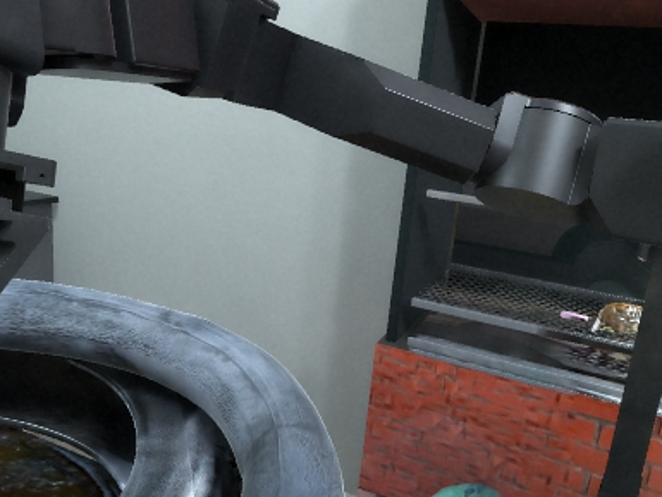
Operator: Please estimate how far pixel (504, 19) lies from the metal grill grate at (506, 322). (in inches) Roughly is fine. Answer in JSON.
Robot: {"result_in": 33}
Operator: Answer this for the image: the metal grill grate at (506, 322) closer to the camera than pixel (239, 14)? Answer in JSON.
Robot: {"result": false}
Operator: Compute the depth of pixel (527, 387) in camera coordinates. (in inches) Roughly is fine. Answer in JSON.
Robot: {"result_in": 47}
Operator: camera to pixel (91, 377) distance pls
(in inches) Roughly is fine. Answer in JSON.
Robot: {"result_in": 24}
Operator: Which one's nearer, pixel (308, 298) or pixel (193, 472)? Answer in JSON.
Robot: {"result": "pixel (193, 472)"}
